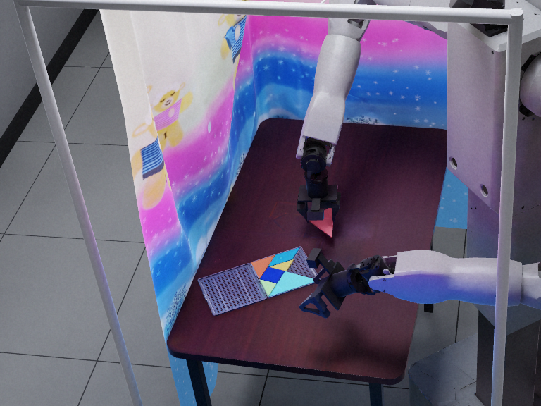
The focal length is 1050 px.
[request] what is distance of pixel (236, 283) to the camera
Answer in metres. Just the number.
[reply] 2.77
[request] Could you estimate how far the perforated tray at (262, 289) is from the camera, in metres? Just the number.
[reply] 2.74
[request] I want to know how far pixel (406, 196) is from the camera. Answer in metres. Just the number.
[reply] 2.97
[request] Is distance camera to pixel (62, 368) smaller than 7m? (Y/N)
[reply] Y.
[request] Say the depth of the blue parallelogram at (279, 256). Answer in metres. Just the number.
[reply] 2.82
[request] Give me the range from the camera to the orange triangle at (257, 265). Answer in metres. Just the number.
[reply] 2.81
